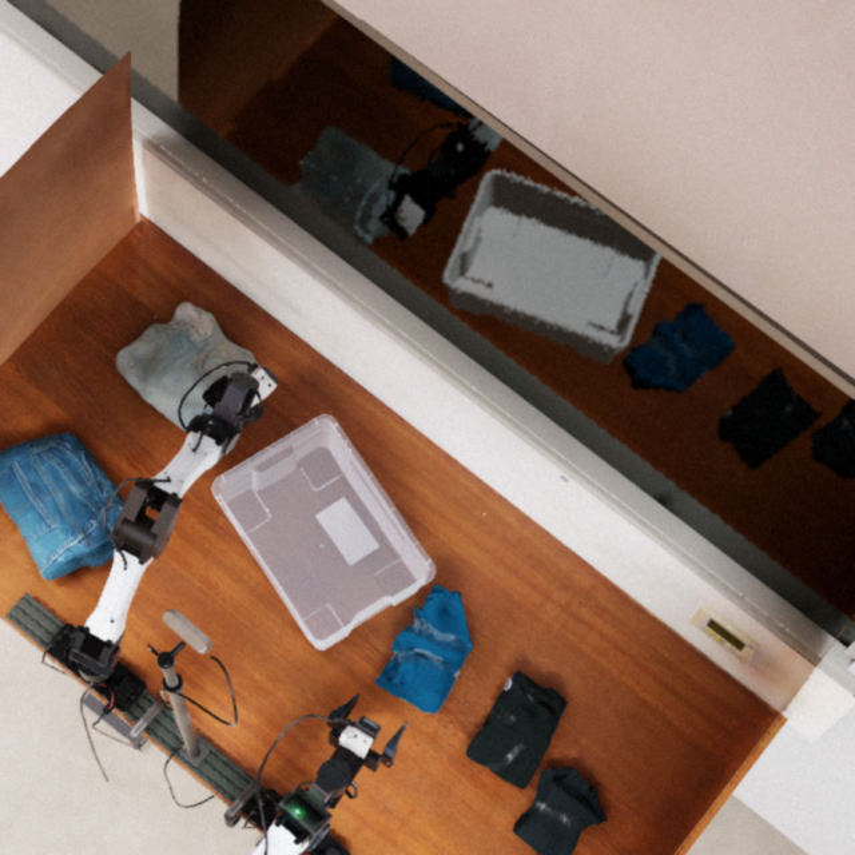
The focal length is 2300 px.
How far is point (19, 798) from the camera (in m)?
5.010
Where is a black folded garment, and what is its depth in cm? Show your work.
Position in the image: (517, 760)
Opposite edges: (493, 773), (545, 686)
Span in pixels = √((545 − 493)² + (773 − 686)²) = 101 px
Physical span ≈ 19.0 cm
Depth = focal length × physical span / span in pixels = 2300 × 19.0 / 101 = 432.7 cm
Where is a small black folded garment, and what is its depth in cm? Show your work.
Position in the image: (571, 806)
Opposite edges: (525, 842), (587, 783)
Span in pixels = √((587 − 525)² + (842 − 783)²) = 86 px
Physical span ≈ 16.1 cm
Depth = focal length × physical span / span in pixels = 2300 × 16.1 / 86 = 430.6 cm
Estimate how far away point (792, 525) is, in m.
3.784
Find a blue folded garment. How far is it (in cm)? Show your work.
Position in the image: (441, 636)
Opposite edges: (404, 701), (459, 591)
Span in pixels = √((459 − 404)² + (701 − 591)²) = 123 px
Physical span ≈ 23.0 cm
Depth = focal length × physical span / span in pixels = 2300 × 23.0 / 123 = 430.1 cm
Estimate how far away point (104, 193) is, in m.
4.378
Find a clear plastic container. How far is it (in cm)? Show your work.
Position in the image: (307, 519)
Opposite edges: (268, 446), (378, 612)
Span in pixels = √((378 − 268)² + (612 − 446)²) = 199 px
Physical span ≈ 38.0 cm
Depth = focal length × physical span / span in pixels = 2300 × 38.0 / 199 = 439.2 cm
